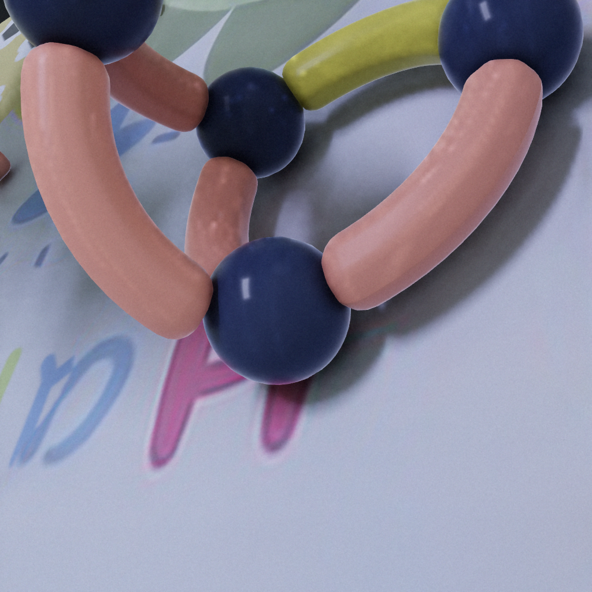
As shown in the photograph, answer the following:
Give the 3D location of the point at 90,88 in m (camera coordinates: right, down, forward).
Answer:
(-0.043, -0.044, 0.172)

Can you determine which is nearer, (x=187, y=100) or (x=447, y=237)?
(x=447, y=237)

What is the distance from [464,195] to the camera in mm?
175

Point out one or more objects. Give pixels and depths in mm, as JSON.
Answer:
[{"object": "dark blue ball", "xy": [262, 117], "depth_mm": 247}, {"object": "pink curved stick", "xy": [488, 131], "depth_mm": 177}]

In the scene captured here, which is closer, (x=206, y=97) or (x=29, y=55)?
(x=29, y=55)

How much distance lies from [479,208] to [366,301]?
0.104ft

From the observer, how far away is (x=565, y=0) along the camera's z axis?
0.191 metres

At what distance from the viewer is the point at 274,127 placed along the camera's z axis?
24.9 centimetres

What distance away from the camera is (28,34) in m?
0.176

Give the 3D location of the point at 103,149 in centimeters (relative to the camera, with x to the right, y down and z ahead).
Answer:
(-4.1, -3.1, 17.3)

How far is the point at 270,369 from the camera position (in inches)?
7.23

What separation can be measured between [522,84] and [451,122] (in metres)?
0.018

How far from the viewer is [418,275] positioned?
7.12 inches

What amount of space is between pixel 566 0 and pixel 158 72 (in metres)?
0.112

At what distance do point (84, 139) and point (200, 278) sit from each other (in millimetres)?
39

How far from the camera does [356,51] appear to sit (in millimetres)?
242

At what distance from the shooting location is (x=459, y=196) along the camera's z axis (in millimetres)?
174
